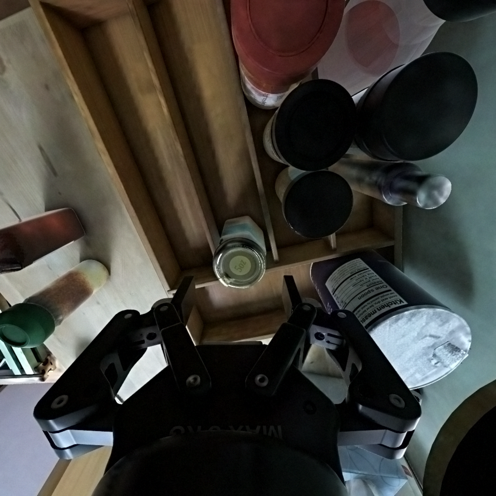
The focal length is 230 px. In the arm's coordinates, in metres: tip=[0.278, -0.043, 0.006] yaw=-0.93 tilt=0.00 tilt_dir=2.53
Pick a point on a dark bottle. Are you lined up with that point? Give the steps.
Dark bottle: at (52, 230)
Spot straight below the gripper: (240, 266)
Gap right in the picture ≈ -0.201 m
Gap up in the picture ≈ 0.019 m
Picture right, in the arm's axes = (cos(yaw), sin(yaw)) = (cos(-0.93), sin(-0.93)) = (0.598, -0.802)
Picture up, in the arm's axes = (-sin(yaw), cos(yaw)) = (0.802, 0.598)
Move = gap right × picture right + gap up × picture up = -0.201 × (0.598, -0.802) + 0.019 × (0.802, 0.598) = (-0.105, 0.173) m
New position = tip + move = (0.278, -0.043) + (-0.105, 0.173) = (0.173, 0.130) m
Length of the move = √((-0.105)² + 0.173²) = 0.202 m
Lined up (within 0.02 m)? 0.202 ≥ 0.02, so no
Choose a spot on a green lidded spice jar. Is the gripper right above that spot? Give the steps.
Green lidded spice jar: at (62, 287)
Spot straight below the gripper: (240, 266)
Gap right in the picture ≈ -0.190 m
Gap up in the picture ≈ -0.038 m
Picture right, in the arm's axes = (cos(yaw), sin(yaw)) = (cos(-0.93), sin(-0.93)) = (0.598, -0.802)
Picture up, in the arm's axes = (-sin(yaw), cos(yaw)) = (0.802, 0.598)
Move = gap right × picture right + gap up × picture up = -0.190 × (0.598, -0.802) + (-0.038) × (0.802, 0.598) = (-0.144, 0.130) m
New position = tip + move = (0.278, -0.043) + (-0.144, 0.130) = (0.134, 0.087) m
Length of the move = √((-0.144)² + 0.130²) = 0.194 m
Lined up (within 0.02 m)? 0.194 ≥ 0.02, so no
